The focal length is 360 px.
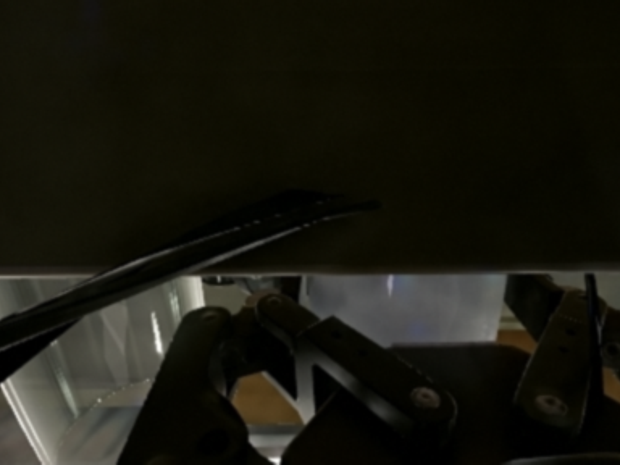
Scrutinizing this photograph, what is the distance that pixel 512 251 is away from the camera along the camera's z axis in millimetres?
52

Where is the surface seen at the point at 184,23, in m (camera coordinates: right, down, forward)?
(-0.015, -0.025, 0.045)

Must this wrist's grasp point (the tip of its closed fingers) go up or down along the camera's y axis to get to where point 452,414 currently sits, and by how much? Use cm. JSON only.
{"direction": "down", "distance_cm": 2.2}

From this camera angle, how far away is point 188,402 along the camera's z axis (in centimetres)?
8.2

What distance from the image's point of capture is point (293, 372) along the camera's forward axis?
11.8cm

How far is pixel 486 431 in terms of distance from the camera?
70 mm

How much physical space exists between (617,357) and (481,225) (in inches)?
3.84

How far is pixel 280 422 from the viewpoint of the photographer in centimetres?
57.5

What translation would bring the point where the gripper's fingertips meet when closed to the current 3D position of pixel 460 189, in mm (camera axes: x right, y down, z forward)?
(-22, -20, -121)

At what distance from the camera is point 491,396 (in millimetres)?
79

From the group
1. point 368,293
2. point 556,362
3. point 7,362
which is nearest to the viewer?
point 7,362

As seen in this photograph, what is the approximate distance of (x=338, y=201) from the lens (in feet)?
0.170

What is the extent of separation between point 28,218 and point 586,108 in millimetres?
79

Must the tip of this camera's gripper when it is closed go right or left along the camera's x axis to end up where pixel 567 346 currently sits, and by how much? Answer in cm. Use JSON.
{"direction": "right", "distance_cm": 1.9}

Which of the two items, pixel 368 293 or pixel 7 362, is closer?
pixel 7 362

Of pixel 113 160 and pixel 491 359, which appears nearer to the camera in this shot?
pixel 113 160

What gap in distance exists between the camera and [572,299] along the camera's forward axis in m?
0.108

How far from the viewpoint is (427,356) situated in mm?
93

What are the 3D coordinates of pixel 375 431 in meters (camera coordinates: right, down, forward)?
(0.014, 0.041, 0.073)

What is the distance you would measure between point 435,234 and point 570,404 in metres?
0.050

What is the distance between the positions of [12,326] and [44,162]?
2.7 cm

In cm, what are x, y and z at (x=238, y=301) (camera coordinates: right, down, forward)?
(-15.1, 14.9, 80.7)

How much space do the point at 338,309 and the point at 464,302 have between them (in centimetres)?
4.3

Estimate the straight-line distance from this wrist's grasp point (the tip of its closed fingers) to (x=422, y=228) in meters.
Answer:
0.122

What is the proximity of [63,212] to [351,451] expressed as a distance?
0.064 meters

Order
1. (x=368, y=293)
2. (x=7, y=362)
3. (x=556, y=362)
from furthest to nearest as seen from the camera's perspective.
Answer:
(x=368, y=293), (x=556, y=362), (x=7, y=362)

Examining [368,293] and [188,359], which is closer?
[188,359]
